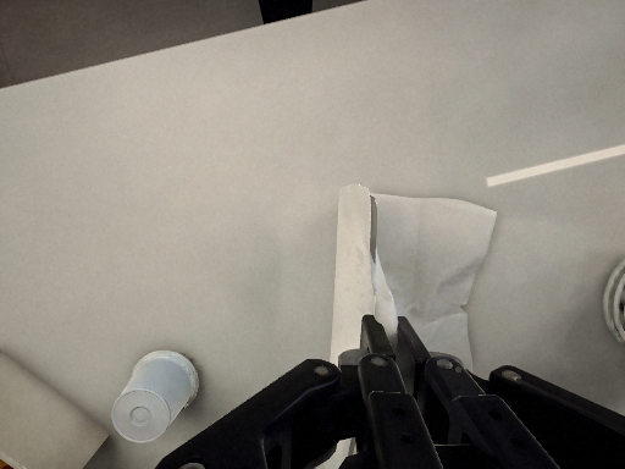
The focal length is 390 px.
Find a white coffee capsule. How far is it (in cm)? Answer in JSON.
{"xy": [169, 387], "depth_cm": 25.7}
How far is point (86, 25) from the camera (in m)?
1.071
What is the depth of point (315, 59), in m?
0.273
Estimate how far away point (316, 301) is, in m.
0.292
